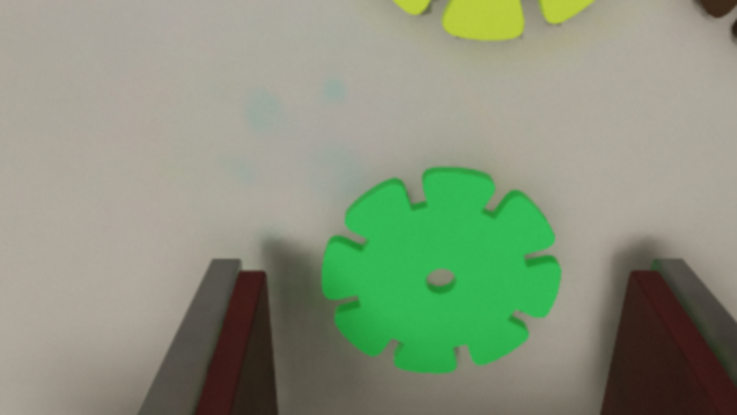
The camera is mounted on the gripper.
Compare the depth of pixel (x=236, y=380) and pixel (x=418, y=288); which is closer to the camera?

pixel (x=236, y=380)

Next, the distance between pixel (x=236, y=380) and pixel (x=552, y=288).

2.0 in

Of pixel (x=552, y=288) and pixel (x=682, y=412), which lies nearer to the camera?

pixel (x=682, y=412)

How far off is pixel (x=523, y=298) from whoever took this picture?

3.9 in

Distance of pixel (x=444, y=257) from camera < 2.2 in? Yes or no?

no

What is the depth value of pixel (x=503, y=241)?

3.7 in

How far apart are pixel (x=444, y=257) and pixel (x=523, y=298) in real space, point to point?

0.5 in

